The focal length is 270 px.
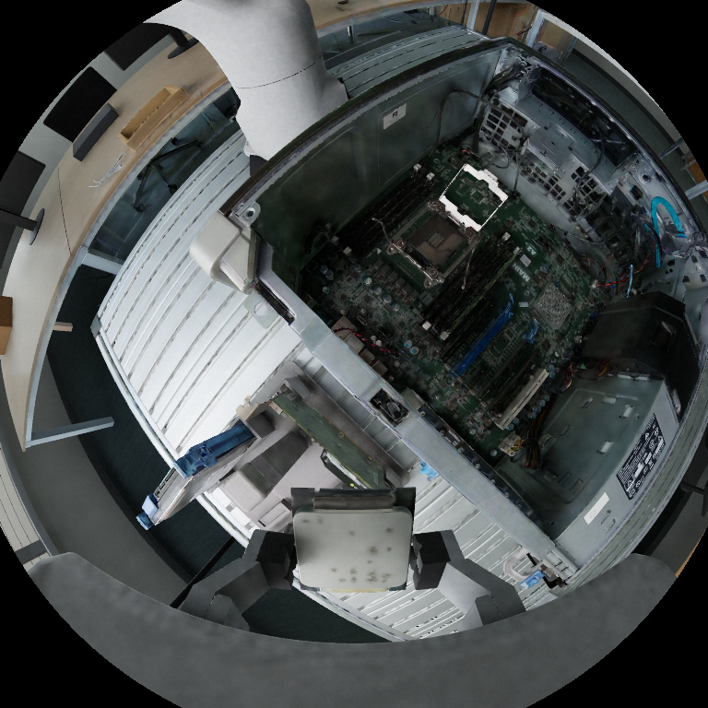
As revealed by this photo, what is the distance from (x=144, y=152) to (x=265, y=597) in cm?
231.8

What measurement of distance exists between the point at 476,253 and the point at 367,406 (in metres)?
0.234

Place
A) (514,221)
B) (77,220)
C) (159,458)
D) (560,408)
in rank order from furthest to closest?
(159,458), (77,220), (514,221), (560,408)

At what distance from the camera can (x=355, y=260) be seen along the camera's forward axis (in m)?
0.279

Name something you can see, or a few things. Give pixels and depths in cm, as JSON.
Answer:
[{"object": "silver cpu", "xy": [332, 535], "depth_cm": 8.2}, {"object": "gpu", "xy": [341, 464], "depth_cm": 23.2}, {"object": "wooden crate", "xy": [152, 123], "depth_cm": 43.1}, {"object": "hard drive", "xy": [193, 470], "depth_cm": 17.4}]

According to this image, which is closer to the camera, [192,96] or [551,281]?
[551,281]

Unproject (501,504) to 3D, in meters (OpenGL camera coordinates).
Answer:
(0.089, -0.091, -0.130)

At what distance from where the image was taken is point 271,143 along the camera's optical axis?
26.9 centimetres

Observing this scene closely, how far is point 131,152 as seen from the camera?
465 mm

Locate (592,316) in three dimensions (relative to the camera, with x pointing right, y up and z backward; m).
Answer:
(0.308, 0.048, -0.253)

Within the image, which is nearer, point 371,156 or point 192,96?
point 371,156

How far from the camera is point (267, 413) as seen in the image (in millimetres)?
318

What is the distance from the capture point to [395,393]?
0.137m

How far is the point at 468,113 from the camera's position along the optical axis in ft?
0.823

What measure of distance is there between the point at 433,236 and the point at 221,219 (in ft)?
0.745

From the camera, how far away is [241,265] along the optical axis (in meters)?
0.151

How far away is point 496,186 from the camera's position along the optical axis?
0.736 ft

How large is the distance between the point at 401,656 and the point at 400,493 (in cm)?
5.9
